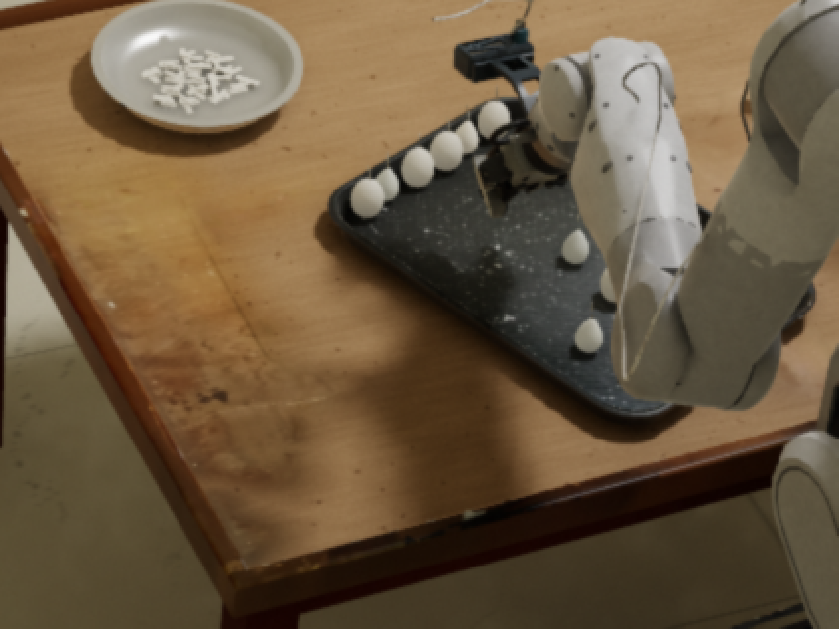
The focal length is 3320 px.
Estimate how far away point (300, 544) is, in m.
2.821
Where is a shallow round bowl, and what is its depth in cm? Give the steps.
Pixel: (183, 26)
Edge pixels: (91, 65), (302, 65)
Span in the image = 302 − 91 = 211 px
Actual span ≈ 21.0 cm
Distance from the camera = focal length × actual span ÷ span in the image = 3320 × 21.0 ÷ 211 = 330.4 cm
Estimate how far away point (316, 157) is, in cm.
323.1
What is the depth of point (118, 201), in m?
3.162
